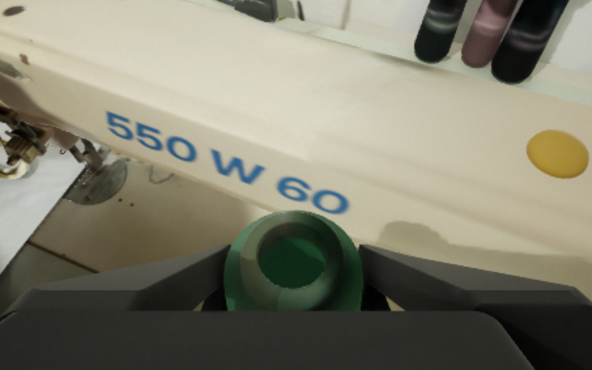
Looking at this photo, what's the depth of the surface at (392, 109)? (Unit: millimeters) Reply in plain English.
The surface at (392, 109) lies at roughly 204mm from the camera.
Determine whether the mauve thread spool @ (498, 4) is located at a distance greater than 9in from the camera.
yes
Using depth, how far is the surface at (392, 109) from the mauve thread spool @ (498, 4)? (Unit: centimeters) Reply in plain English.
Measured in 3D, the distance from the surface at (392, 109) to the mauve thread spool @ (498, 4) is 32.9cm.
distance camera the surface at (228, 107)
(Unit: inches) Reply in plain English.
In this image, the depth of the surface at (228, 107) is roughly 8.3in.
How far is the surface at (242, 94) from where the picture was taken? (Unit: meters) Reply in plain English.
The z-distance from the camera to the surface at (242, 94) is 0.209m.
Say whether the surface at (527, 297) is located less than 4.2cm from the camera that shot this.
no
